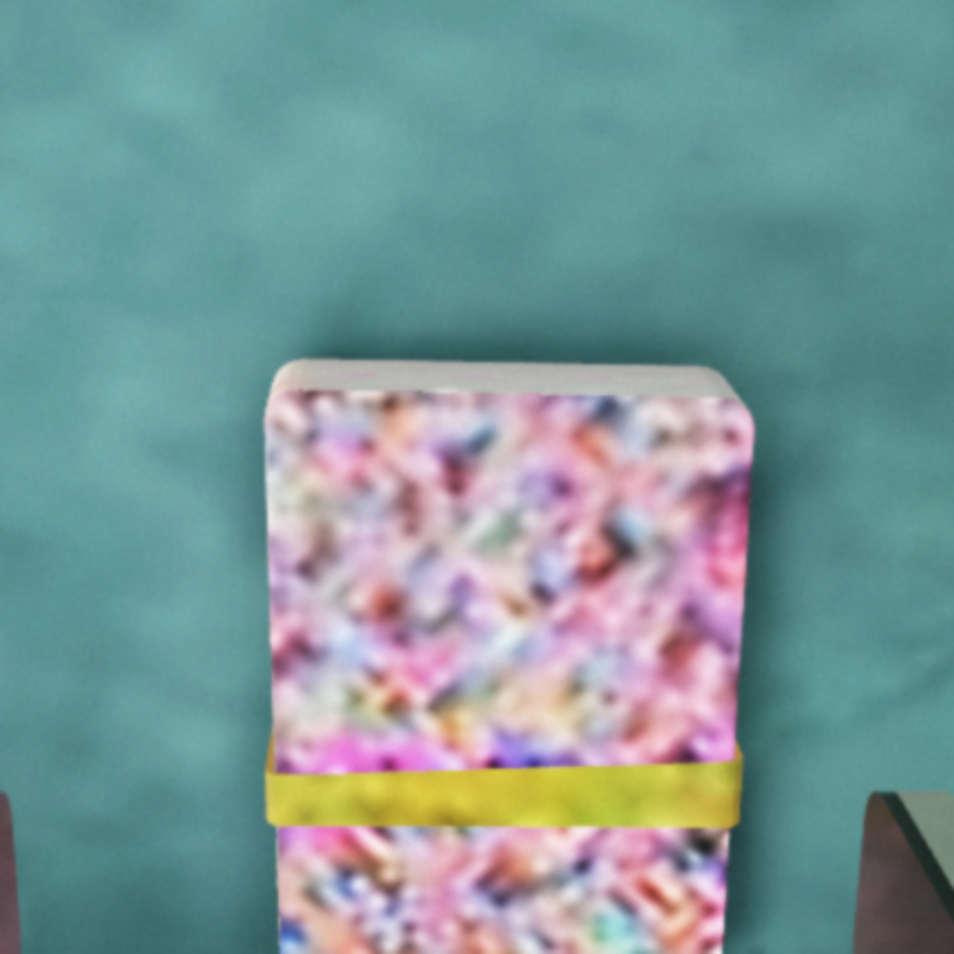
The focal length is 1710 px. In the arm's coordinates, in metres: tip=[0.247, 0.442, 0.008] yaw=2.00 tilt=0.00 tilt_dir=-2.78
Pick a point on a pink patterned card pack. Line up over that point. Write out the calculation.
Pink patterned card pack: pixel (550, 685)
Spot straight below the gripper: (428, 688)
Error right in the image ≈ 0.015 m
Error up in the image ≈ 0.000 m
Image right, in the arm's axes = (cos(yaw), sin(yaw)) = (cos(2.00), sin(2.00)) = (-0.416, 0.909)
Image up, in the arm's axes = (-sin(yaw), cos(yaw)) = (-0.909, -0.416)
Move = error right × image right + error up × image up = 0.015 × (-0.416, 0.909) + 0.000 × (-0.909, -0.416) = (-0.006, 0.014) m
Target = tip + move = (0.247, 0.442) + (-0.006, 0.014) = (0.241, 0.456) m
Length of the move = √((-0.006)² + 0.014²) = 0.015 m
Lined up before the move (within 0.02 m)? 0.015 < 0.02, so yes
